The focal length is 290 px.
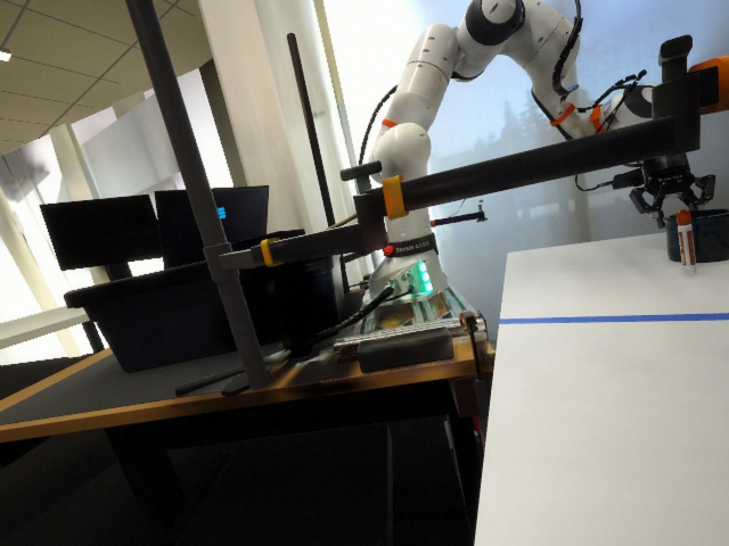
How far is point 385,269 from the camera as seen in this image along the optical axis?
712 mm

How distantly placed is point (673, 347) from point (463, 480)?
0.66 meters

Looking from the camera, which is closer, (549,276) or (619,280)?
(619,280)

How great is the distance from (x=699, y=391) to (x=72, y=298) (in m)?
1.03

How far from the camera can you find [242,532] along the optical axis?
806mm

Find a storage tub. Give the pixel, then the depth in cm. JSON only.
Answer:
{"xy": [157, 319], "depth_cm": 68.7}

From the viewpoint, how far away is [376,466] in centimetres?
92.1

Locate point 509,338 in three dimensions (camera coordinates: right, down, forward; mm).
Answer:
(230, 104, 463)

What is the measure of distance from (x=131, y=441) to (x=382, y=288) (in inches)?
35.13

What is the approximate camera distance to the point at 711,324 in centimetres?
38.3

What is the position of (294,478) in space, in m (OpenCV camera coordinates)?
(-0.227, 0.666, 0.946)

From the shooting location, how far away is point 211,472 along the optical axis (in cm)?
119.8

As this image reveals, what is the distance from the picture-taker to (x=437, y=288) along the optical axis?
700mm

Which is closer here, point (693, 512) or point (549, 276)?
point (693, 512)

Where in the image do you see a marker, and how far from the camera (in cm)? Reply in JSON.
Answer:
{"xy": [687, 241], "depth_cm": 53.0}

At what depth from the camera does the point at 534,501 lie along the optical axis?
22.1 centimetres

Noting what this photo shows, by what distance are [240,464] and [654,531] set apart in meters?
1.20

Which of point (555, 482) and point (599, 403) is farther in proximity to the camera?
point (599, 403)

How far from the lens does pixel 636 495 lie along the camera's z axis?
0.21 meters
